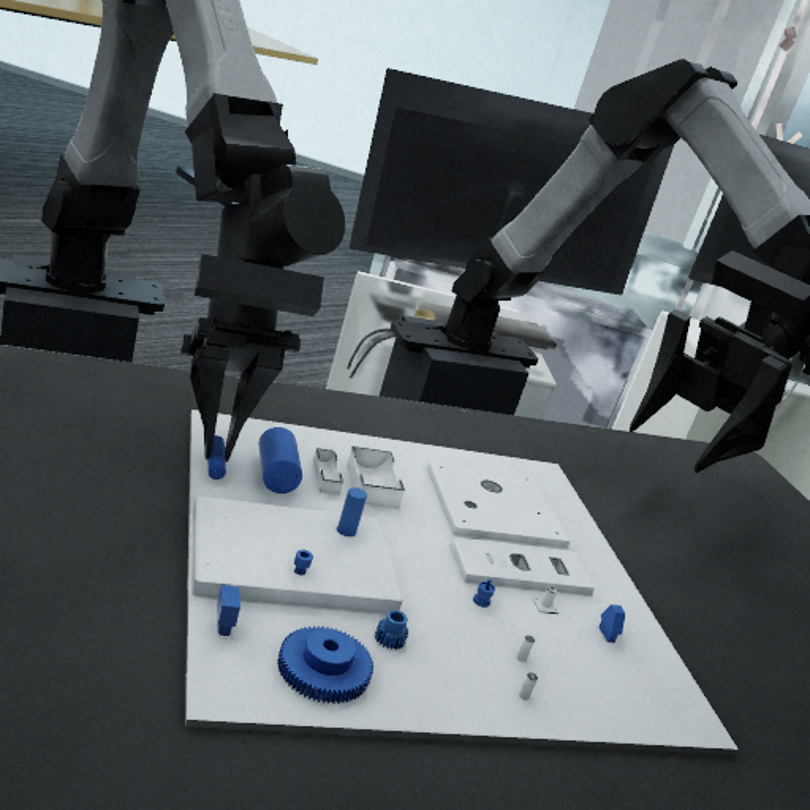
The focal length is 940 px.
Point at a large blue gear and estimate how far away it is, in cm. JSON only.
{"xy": [333, 669], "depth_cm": 59.7}
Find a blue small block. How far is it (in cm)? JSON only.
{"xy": [616, 627], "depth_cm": 72.4}
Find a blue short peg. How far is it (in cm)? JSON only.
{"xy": [350, 524], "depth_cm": 73.3}
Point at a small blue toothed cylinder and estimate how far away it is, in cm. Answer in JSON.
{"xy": [386, 628], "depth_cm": 65.1}
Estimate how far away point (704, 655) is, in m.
0.761
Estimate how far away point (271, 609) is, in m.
0.655
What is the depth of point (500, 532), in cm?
81.7
